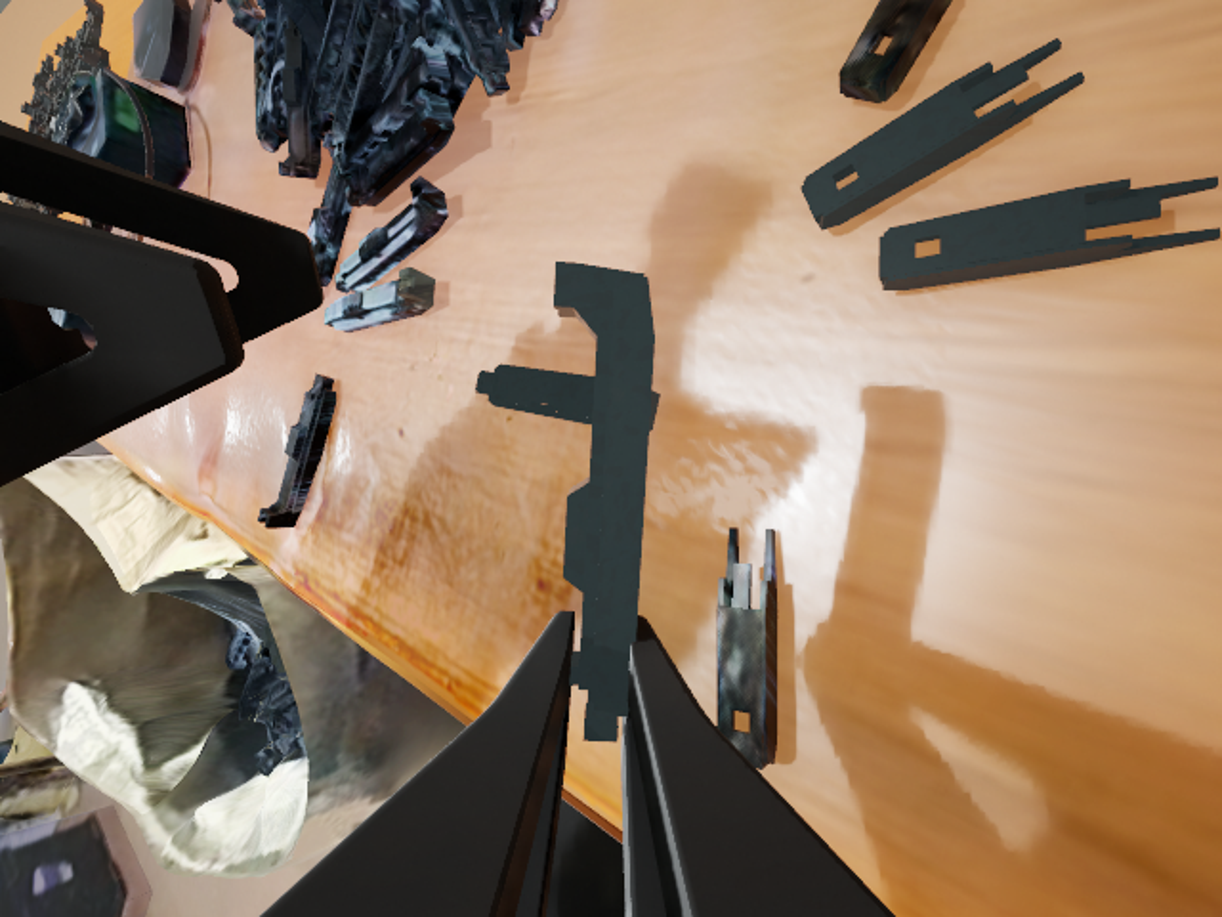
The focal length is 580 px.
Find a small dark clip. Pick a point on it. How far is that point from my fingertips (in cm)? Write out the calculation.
Where the fingertips would meet: pixel (599, 639), depth ≈ 10.6 cm
Small dark clip: pixel (898, 159), depth ≈ 13.5 cm
Forward = object depth - fingertip depth = 13.5 - 10.6 = 2.9 cm
Right of the fingertips ≈ 6.9 cm
Down from the fingertips ≈ -10.3 cm
Distance = √(forward² + right² + down²) = √(2.9² + 6.9² + (-10.3)²) = 12.7 cm
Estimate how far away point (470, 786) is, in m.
0.054
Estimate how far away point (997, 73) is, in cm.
12.5
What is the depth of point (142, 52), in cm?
47.9
